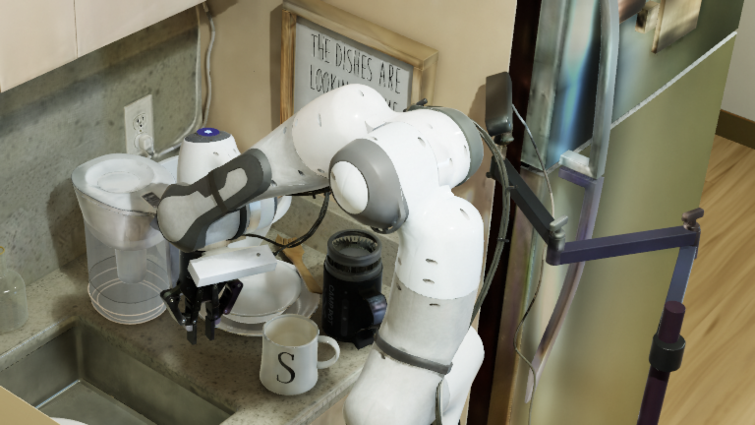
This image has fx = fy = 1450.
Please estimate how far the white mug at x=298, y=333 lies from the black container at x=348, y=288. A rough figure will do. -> 0.1 m
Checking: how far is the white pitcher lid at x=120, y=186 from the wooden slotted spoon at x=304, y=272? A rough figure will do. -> 0.4 m
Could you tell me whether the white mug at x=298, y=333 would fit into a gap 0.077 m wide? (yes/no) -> no
